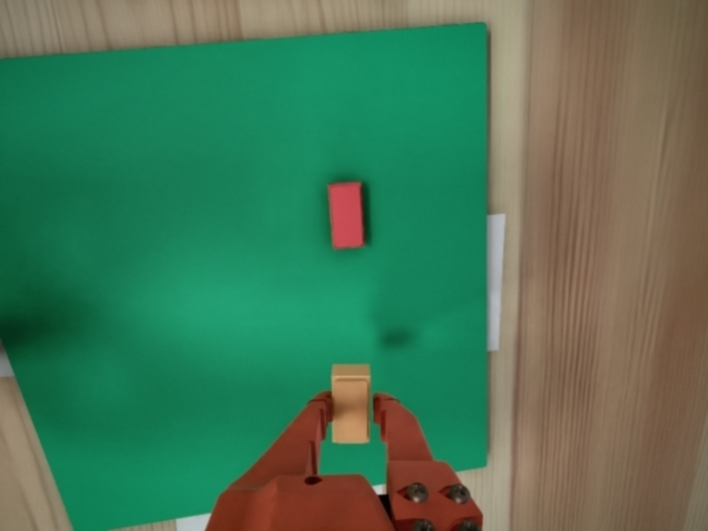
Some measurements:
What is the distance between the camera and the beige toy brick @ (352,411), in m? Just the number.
0.165

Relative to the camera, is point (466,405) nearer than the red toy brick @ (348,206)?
nope

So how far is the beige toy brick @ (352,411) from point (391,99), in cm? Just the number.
14.3

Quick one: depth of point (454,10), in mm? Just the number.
191

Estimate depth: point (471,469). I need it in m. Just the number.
0.268

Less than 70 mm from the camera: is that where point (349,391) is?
nope

